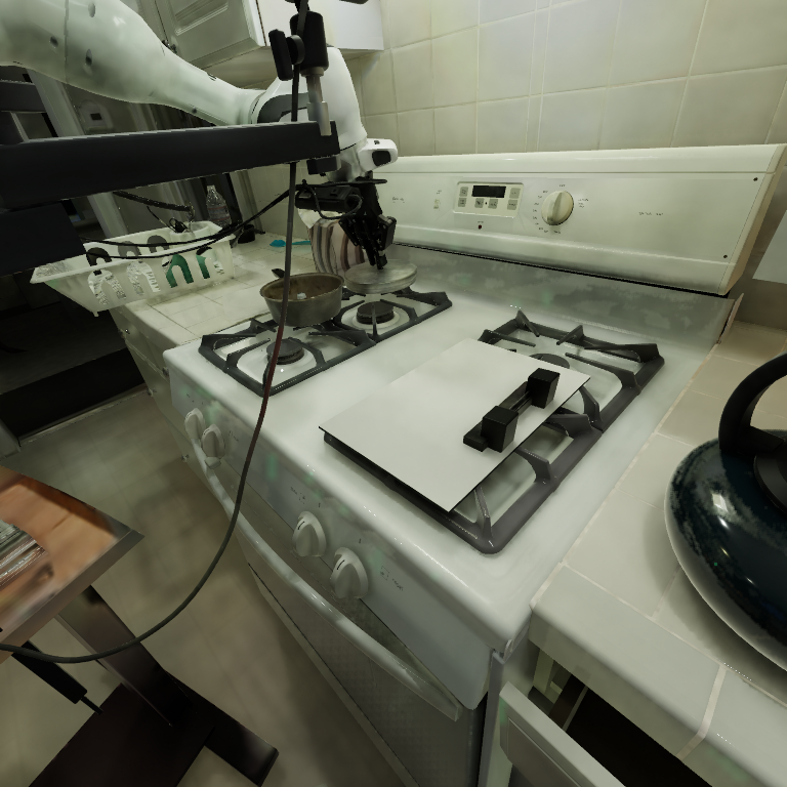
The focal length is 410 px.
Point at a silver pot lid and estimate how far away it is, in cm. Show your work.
Pixel: (378, 276)
Endpoints: (345, 273), (417, 273)
Span in pixels = 417 − 345 = 72 px
True span ≈ 15.2 cm
Depth = focal length × true span / span in pixels = 410 × 15.2 / 72 = 86.6 cm
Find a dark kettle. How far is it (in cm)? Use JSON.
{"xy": [748, 562], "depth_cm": 25.8}
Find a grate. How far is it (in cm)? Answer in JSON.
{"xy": [443, 300], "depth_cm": 85.9}
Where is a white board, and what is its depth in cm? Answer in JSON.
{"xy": [435, 425], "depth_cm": 47.1}
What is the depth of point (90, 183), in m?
0.201
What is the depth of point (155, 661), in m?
0.888
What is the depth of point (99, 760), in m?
0.928
